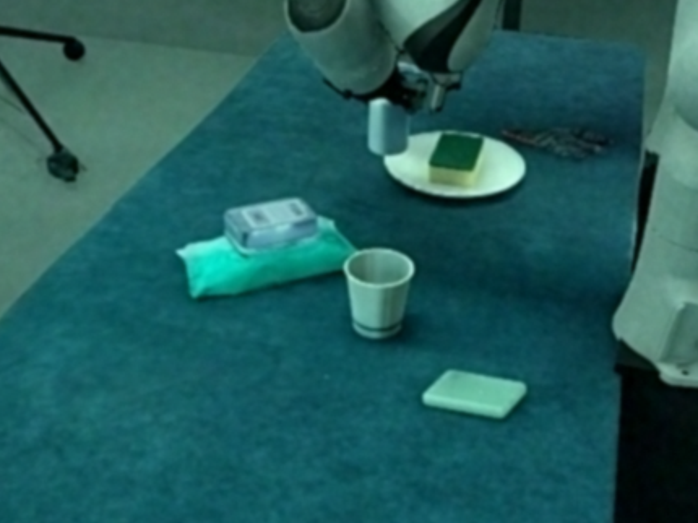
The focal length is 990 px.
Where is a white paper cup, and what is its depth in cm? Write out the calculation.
Location: (372, 294)
Edges: (379, 250), (379, 337)
Size in the image = 337 - 250 = 87 px
Actual size ~ 9.7 cm
Distance = focal length * actual size / size in the image = 990 * 9.7 / 87 = 110.4 cm
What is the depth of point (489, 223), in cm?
131.7
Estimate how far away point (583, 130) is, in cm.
155.5
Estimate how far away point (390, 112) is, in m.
1.30
